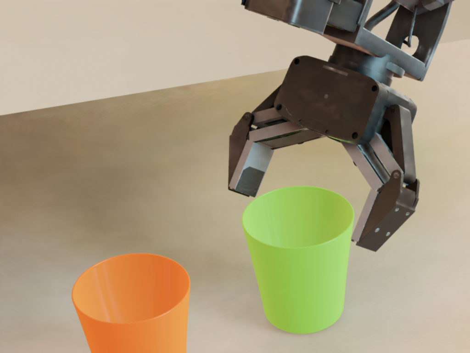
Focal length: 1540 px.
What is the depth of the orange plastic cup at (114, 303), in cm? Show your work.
Real size ≈ 8.0 cm
Edge pixels: (73, 303), (188, 303)
Size in pixels = 188 - 73 = 115 px
Distance = focal length * real size / size in pixels = 1540 * 8.0 / 115 = 107.1 cm
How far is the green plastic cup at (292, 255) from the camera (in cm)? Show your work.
Real size ≈ 10.5 cm
Edge pixels: (284, 330), (301, 185)
Size in pixels = sqrt((301 - 284)^2 + (330 - 185)^2) = 146 px
Distance = focal length * real size / size in pixels = 1540 * 10.5 / 146 = 110.8 cm
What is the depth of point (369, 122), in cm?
103.1
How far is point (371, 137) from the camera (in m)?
1.037
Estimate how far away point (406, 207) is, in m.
1.030
